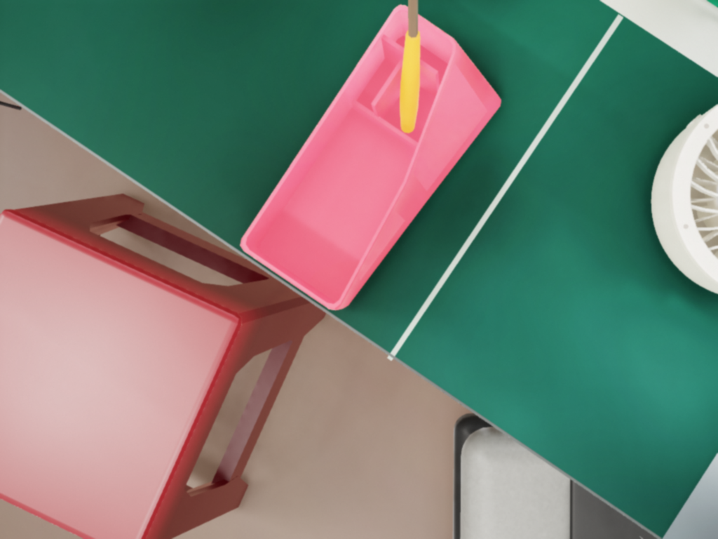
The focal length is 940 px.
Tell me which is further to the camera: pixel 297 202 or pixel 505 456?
pixel 505 456

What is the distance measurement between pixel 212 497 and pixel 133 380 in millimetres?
306

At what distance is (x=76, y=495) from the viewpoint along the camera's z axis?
983 mm

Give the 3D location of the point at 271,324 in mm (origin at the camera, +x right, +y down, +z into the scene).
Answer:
(-104, 65, 1116)

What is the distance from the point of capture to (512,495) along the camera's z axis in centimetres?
122.0

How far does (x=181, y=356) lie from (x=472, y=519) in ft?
1.582

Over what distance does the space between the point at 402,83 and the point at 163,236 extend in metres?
0.737

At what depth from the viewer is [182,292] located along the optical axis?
0.981 m

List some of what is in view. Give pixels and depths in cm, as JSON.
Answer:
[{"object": "screwdriver", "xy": [410, 98], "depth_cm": 63.5}, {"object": "red plastic bin", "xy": [371, 194], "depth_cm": 68.4}]

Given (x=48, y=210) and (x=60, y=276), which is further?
(x=48, y=210)

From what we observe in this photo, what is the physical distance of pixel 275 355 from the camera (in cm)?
128.3

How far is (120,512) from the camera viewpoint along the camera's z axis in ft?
3.214

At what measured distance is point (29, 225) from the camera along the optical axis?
990 mm

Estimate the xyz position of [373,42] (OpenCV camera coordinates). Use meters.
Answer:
(0.009, -0.147, 0.611)

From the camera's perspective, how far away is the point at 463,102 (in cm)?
64.0

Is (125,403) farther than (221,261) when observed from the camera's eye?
No

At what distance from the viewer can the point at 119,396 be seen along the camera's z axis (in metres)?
0.981

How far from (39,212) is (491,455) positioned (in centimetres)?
63.5
